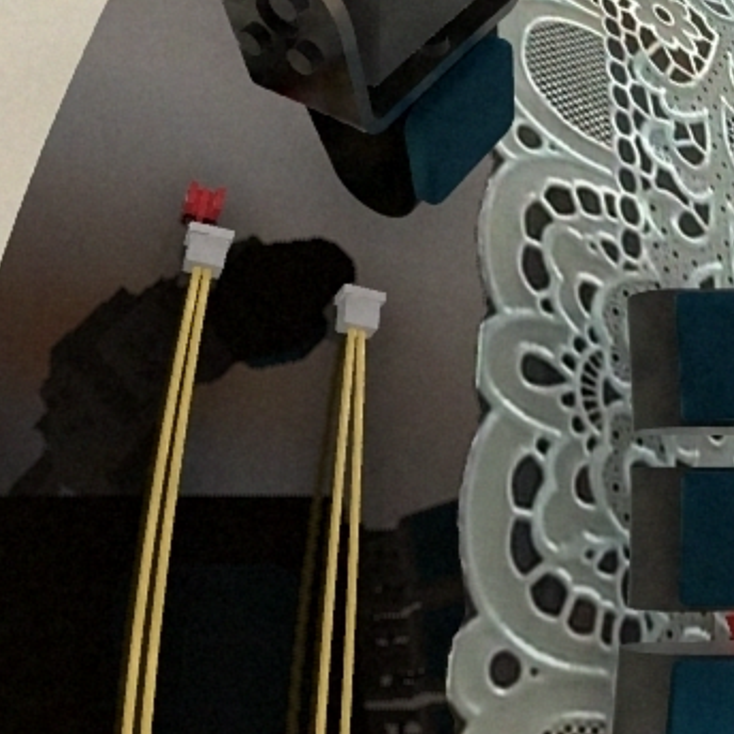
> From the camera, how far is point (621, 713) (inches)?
Estimated at 4.6 inches.
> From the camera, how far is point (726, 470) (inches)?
Estimated at 4.8 inches.
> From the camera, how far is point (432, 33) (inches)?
Estimated at 3.7 inches.
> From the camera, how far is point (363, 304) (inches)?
Estimated at 5.3 inches.
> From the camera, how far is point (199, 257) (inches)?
Estimated at 4.9 inches.
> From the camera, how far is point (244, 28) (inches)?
Estimated at 3.4 inches.
